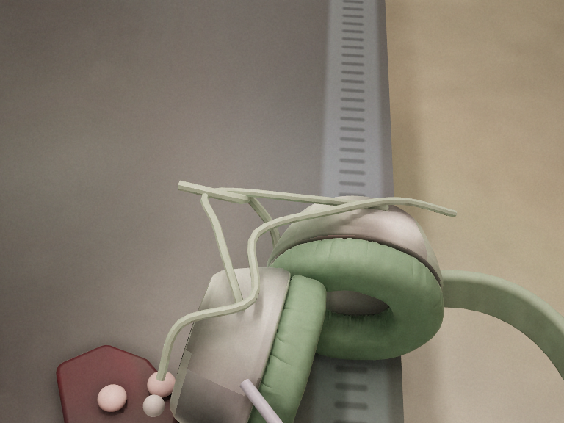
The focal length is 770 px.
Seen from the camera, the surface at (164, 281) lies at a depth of 463 millimeters.
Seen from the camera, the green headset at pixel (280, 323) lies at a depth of 339 millimeters.
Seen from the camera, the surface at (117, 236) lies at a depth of 486 millimeters.
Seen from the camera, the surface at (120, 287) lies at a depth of 460 millimeters.
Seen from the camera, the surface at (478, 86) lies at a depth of 1815 millimeters.
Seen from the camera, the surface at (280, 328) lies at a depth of 336 millimeters.
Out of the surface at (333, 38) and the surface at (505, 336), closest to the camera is the surface at (333, 38).
